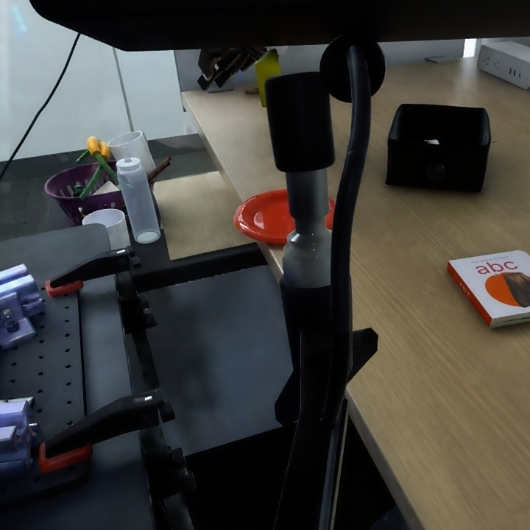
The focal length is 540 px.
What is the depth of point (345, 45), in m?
0.15
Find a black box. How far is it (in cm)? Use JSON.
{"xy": [417, 169], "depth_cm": 74.5}
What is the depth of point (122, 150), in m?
1.07
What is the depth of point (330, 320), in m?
0.18
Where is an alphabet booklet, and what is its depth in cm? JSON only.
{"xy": [504, 282], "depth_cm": 55.7}
